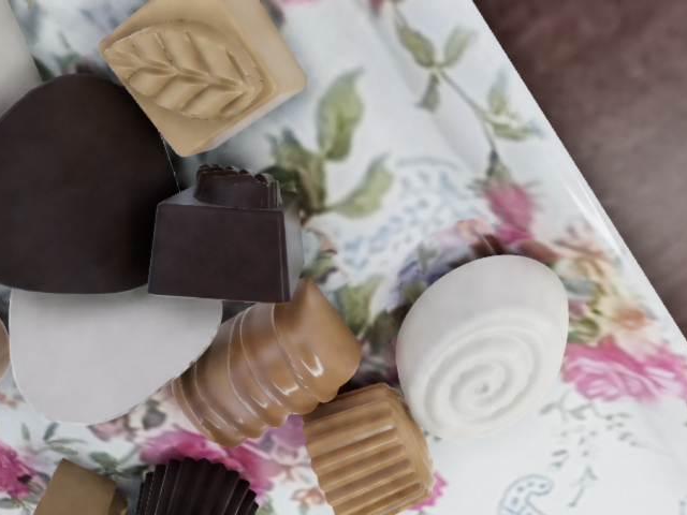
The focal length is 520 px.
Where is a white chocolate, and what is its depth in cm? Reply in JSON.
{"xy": [483, 328], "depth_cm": 8.5}
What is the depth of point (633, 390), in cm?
10.5
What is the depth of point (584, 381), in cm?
10.9
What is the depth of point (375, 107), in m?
0.088
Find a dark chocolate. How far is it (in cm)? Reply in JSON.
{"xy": [246, 235], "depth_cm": 7.7}
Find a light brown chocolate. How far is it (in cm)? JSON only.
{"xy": [228, 58], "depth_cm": 6.8}
